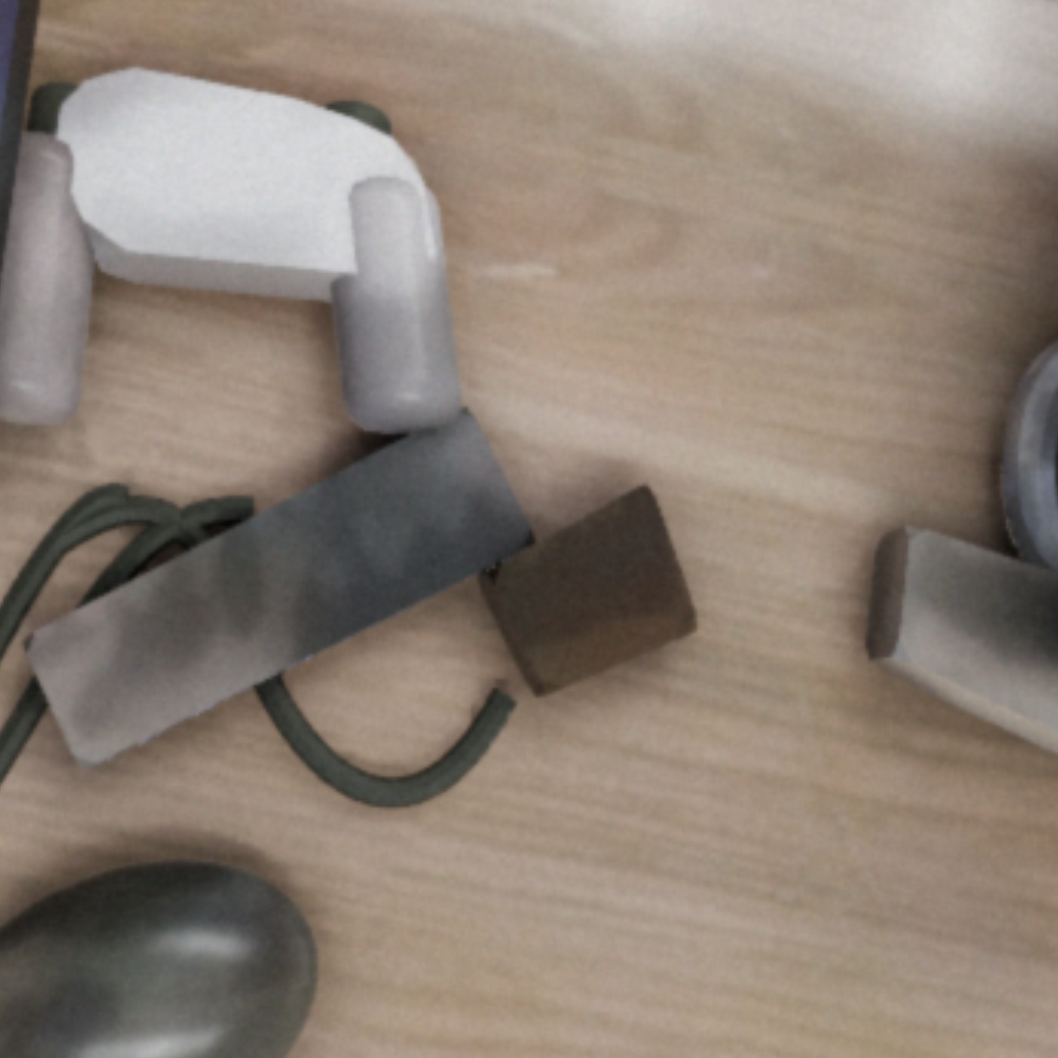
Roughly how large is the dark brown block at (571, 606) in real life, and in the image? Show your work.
True size: about 5.9 cm
Opposite edges: (505, 640), (675, 555)
Size in pixels = sqrt((675 - 505)^2 + (640 - 555)^2) = 190 px
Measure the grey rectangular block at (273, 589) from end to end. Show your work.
True size: about 15.4 cm
Opposite edges: (49, 701), (504, 474)
Size in pixels = sqrt((504 - 49)^2 + (701 - 474)^2) = 508 px
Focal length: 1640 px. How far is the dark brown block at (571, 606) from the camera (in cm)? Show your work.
Distance from the camera = focal length * true size / size in pixels = 1640 * 5.9 / 190 = 50.9 cm
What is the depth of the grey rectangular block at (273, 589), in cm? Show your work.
Distance from the camera = focal length * true size / size in pixels = 1640 * 15.4 / 508 = 49.7 cm
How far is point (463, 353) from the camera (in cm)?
53.9
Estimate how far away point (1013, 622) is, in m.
0.496
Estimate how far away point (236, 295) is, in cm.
54.1
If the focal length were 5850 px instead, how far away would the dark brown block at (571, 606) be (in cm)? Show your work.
Distance from the camera = focal length * true size / size in pixels = 5850 * 5.9 / 190 = 181.7 cm
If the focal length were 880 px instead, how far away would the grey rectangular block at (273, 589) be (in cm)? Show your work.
Distance from the camera = focal length * true size / size in pixels = 880 * 15.4 / 508 = 26.7 cm
